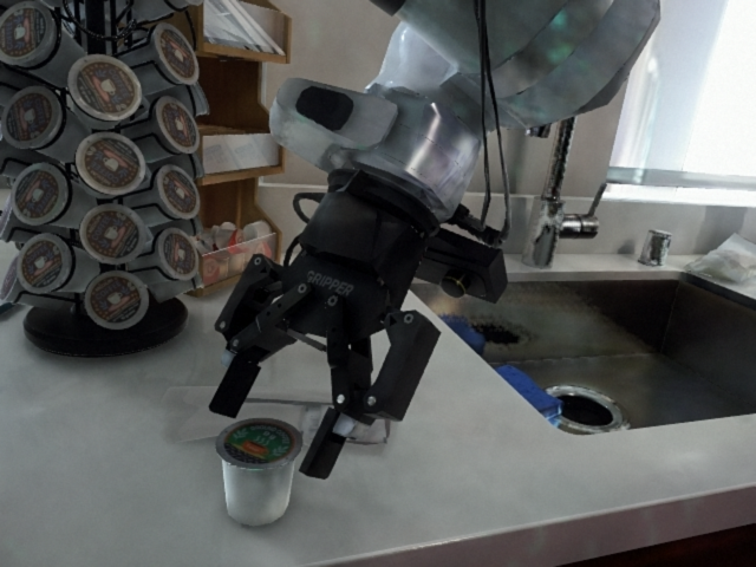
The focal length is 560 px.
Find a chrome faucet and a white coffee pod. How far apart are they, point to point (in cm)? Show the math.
Chrome faucet: at (539, 247), depth ~ 90.5 cm
White coffee pod: at (253, 471), depth ~ 30.9 cm
Difference across the image ~ 36.8 cm
Depth difference = 90.5 - 30.9 = 59.6 cm
Total distance = sqrt(difference across the image**2 + depth difference**2) = sqrt(36.8**2 + 59.6**2) = 70.0 cm
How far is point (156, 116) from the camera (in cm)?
45.5
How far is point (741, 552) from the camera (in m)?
0.458
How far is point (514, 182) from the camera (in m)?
0.974
